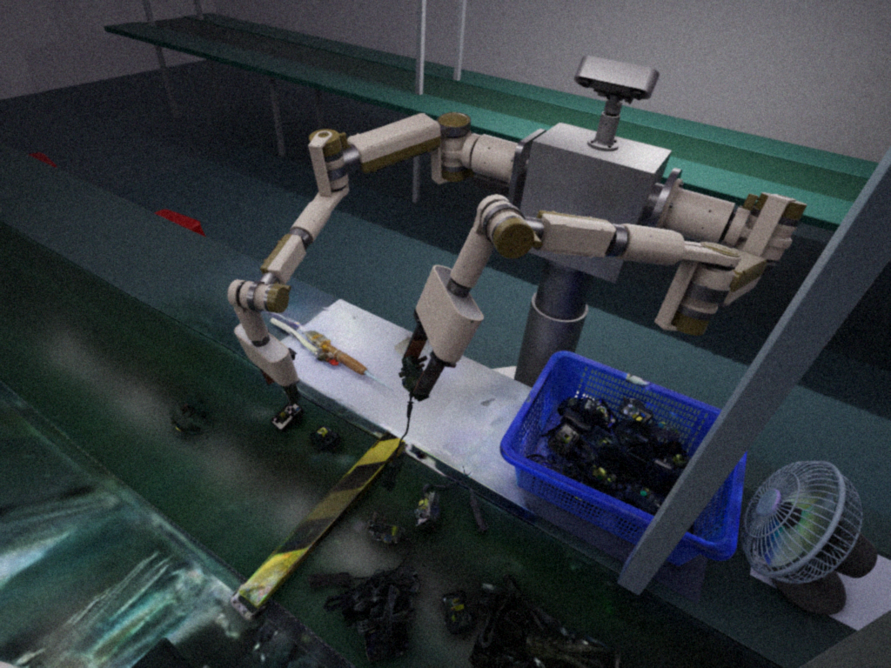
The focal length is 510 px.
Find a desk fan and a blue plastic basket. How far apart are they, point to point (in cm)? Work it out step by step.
Desk fan: at (815, 531), depth ≈ 88.1 cm
Blue plastic basket: at (561, 365), depth ≈ 128.0 cm
Offset across the image ≈ 43.8 cm
Depth offset = 128.0 − 88.1 = 39.9 cm
Distance = √(offset across the image² + depth offset²) = √(43.8² + 39.9²) = 59.2 cm
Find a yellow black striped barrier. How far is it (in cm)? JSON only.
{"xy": [377, 462], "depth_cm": 113.9}
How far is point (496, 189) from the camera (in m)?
1.271
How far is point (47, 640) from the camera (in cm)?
86.2
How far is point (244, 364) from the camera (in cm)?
139.1
